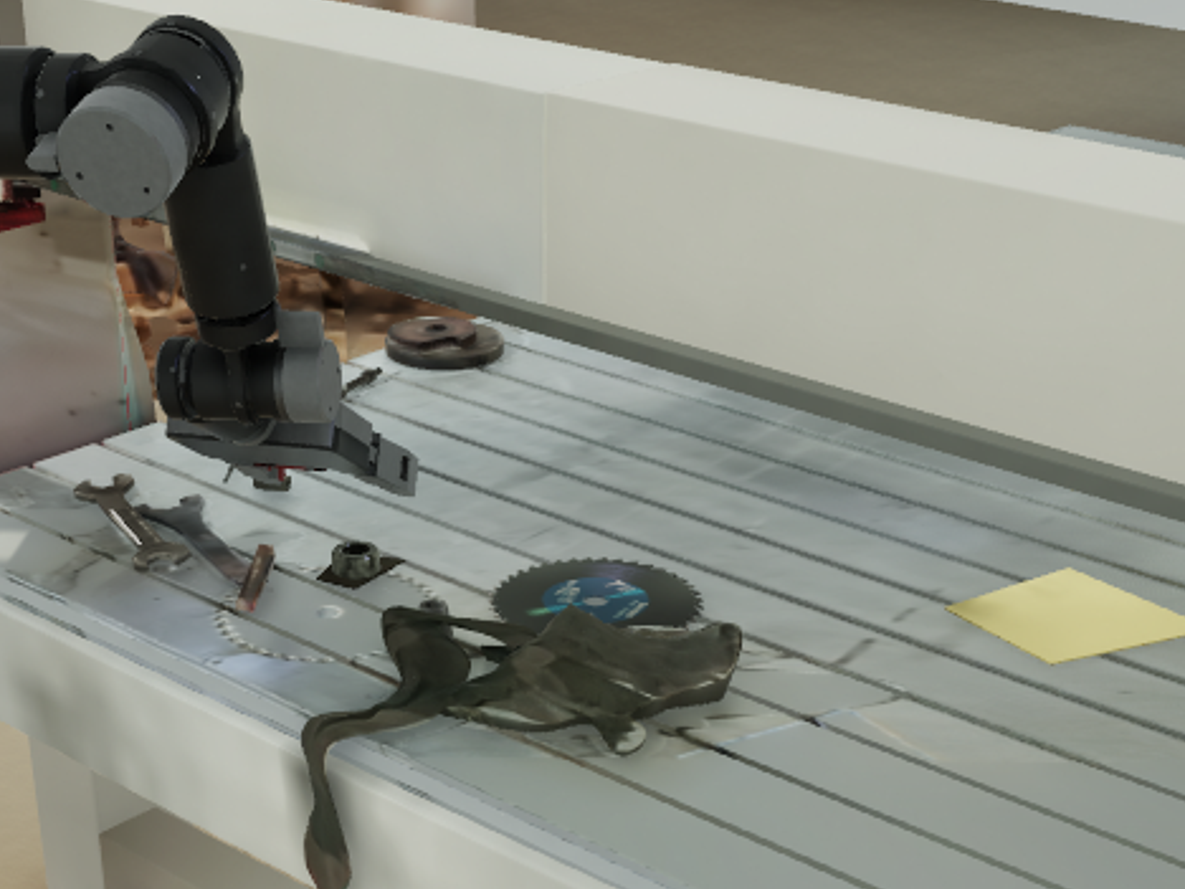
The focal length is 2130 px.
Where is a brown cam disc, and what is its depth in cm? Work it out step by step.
Position in the image: (434, 333)
Edge pixels: (387, 339), (475, 329)
Apparent size = √((475 − 387)² + (339 − 329)²) = 89 px
Actual size ≈ 10.7 cm
Distance from the camera = focal length × actual size / apparent size = 2130 × 10.7 / 89 = 256.1 cm
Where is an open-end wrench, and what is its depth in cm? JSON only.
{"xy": [112, 502], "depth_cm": 207.6}
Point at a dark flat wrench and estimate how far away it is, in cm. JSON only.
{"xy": [224, 558], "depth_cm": 197.4}
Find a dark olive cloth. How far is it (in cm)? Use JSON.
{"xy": [581, 682], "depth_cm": 172.0}
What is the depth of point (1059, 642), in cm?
185.6
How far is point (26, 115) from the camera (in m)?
1.330
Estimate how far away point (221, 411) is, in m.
1.520
